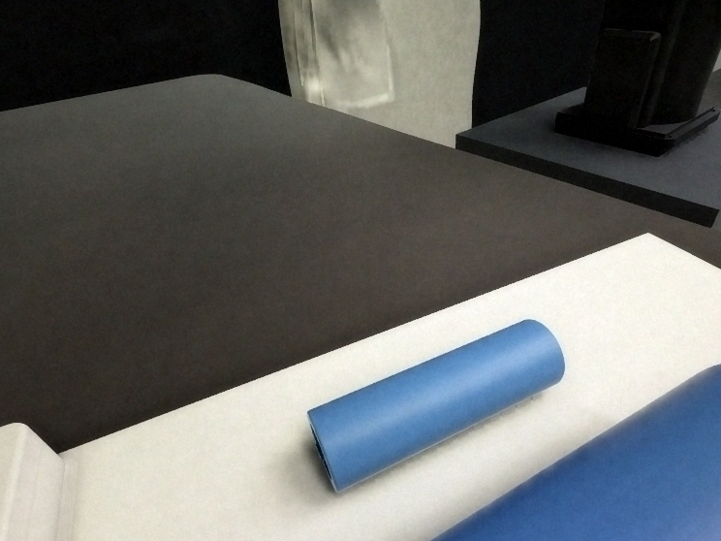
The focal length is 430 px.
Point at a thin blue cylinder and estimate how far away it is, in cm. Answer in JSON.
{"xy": [370, 439], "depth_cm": 7.1}
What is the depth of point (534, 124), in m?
0.257
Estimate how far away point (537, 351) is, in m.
0.083
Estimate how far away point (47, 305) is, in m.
0.135
